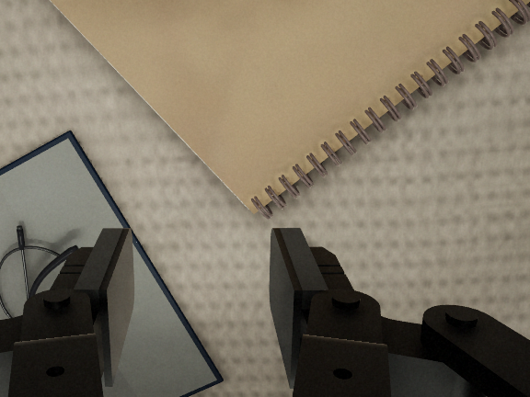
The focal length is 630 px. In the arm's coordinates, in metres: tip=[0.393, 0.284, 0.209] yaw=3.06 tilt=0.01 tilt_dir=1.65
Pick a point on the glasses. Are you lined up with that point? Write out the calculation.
Glasses: pixel (21, 244)
Spot straight below the gripper: (202, 138)
Gap right in the picture ≈ -0.091 m
Gap up in the picture ≈ -0.055 m
Picture right, in the arm's axes = (cos(yaw), sin(yaw)) = (cos(3.06), sin(3.06)) = (-0.997, 0.082)
Picture up, in the arm's axes = (-sin(yaw), cos(yaw)) = (-0.082, -0.997)
Move = gap right · picture right + gap up · picture up = -0.091 · (-0.997, 0.082) + (-0.055) · (-0.082, -0.997) = (0.095, 0.047) m
New position = tip + move = (0.393, 0.284) + (0.095, 0.047) = (0.488, 0.331) m
Length of the move = √(0.095² + 0.047²) = 0.106 m
Lined up (within 0.02 m)? 0.106 ≥ 0.02, so no
